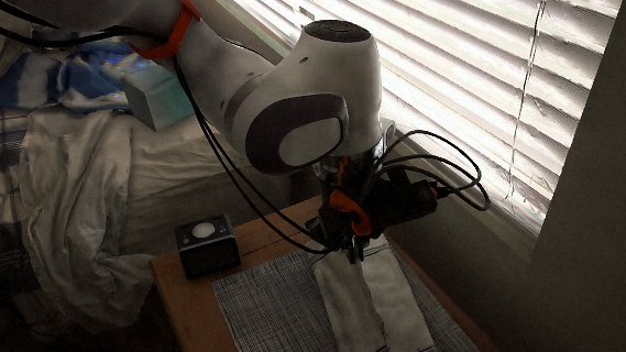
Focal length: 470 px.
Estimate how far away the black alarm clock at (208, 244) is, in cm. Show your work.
Actual size: about 9.9 cm
Opposite edges: (178, 254), (235, 237)
Size in pixels = sqrt((235 - 178)^2 + (254 - 237)^2) = 59 px
Distance from the camera = focal length * actual size / size in pixels = 470 * 9.9 / 59 = 78.9 cm
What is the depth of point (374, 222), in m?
0.521
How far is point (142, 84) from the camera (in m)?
1.111
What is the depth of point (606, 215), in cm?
58.0
